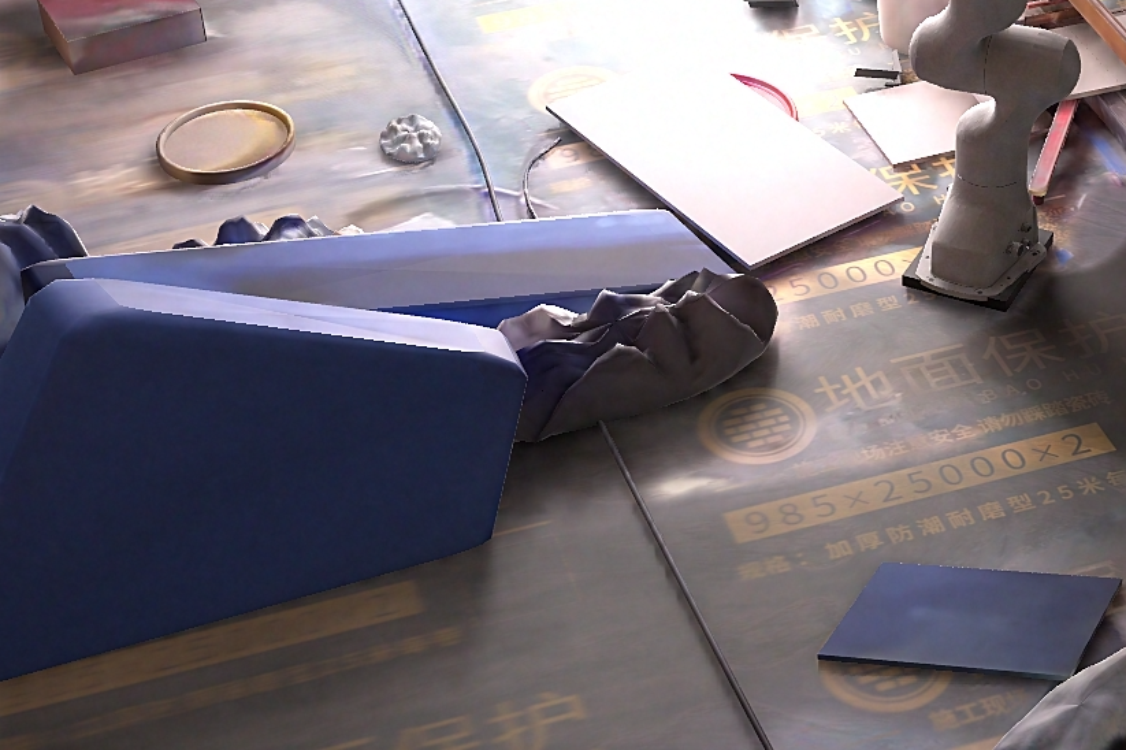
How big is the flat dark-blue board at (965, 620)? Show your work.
Real size ≈ 31.9 cm
Opposite edges: (846, 612), (1097, 629)
Apparent size = √((1097 − 846)² + (629 − 612)²) = 252 px
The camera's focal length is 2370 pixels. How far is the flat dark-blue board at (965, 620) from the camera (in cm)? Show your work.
Distance = focal length × real size / apparent size = 2370 × 31.9 / 252 = 300.0 cm
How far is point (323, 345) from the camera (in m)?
3.184
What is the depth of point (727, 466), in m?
3.321
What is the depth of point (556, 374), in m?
3.353
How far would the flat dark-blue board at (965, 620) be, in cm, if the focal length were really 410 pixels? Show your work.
Distance = focal length × real size / apparent size = 410 × 31.9 / 252 = 51.9 cm
